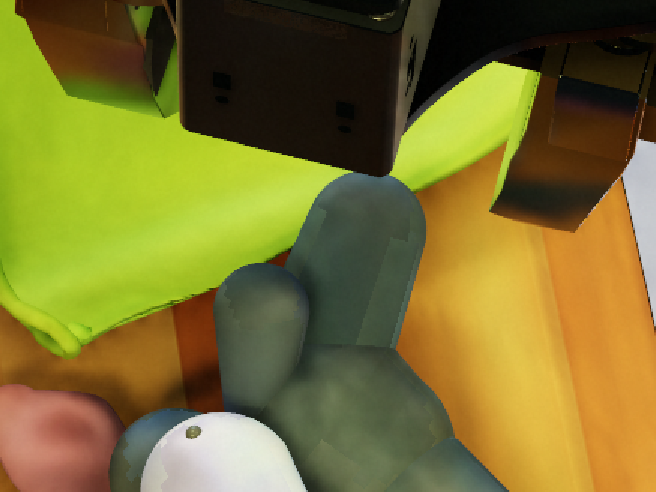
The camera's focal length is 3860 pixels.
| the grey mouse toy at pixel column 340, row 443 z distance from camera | 58.8 cm |
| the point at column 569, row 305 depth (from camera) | 62.9 cm |
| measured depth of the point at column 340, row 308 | 59.3 cm |
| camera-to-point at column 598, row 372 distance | 62.3 cm |
